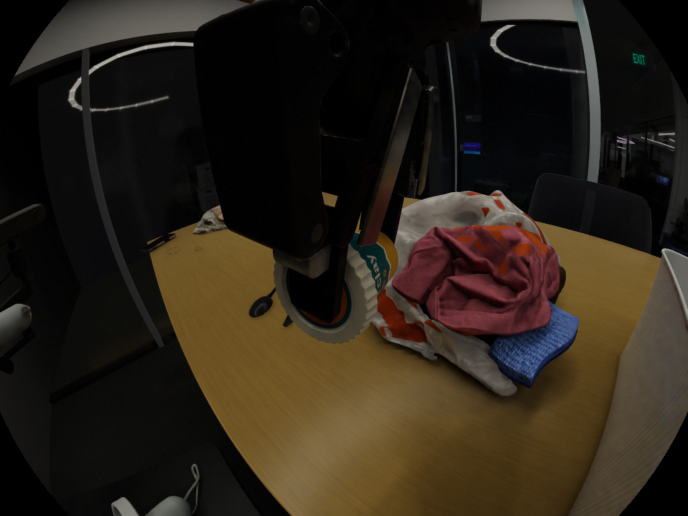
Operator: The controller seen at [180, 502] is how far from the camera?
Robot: 158 mm
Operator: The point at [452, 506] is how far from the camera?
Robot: 126 mm
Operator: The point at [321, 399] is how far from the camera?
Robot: 249 mm
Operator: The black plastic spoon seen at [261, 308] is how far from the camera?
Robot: 400 mm
